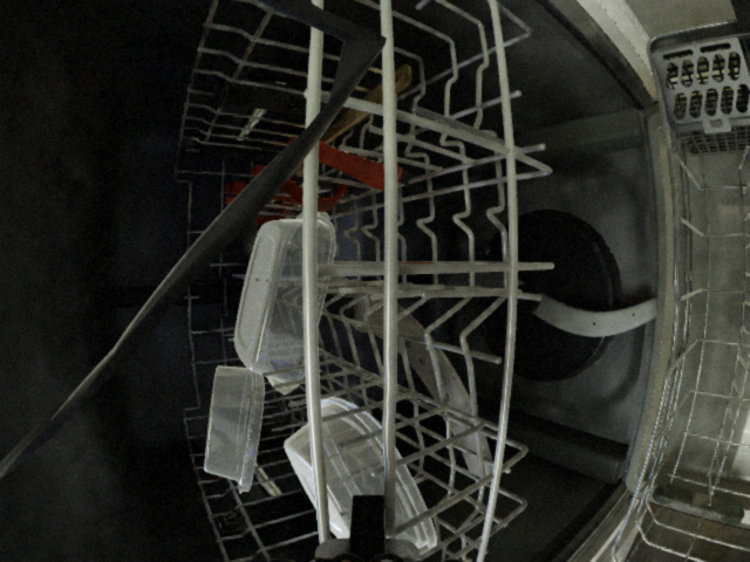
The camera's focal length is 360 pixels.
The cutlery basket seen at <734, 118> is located 15.2in from the end effector's fingertips.
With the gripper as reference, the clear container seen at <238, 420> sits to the left.
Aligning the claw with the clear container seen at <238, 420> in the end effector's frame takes 6.1in left and 2.8in down.
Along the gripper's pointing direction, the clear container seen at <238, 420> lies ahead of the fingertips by 9.4in.
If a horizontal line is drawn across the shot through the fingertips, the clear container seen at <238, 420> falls above it.
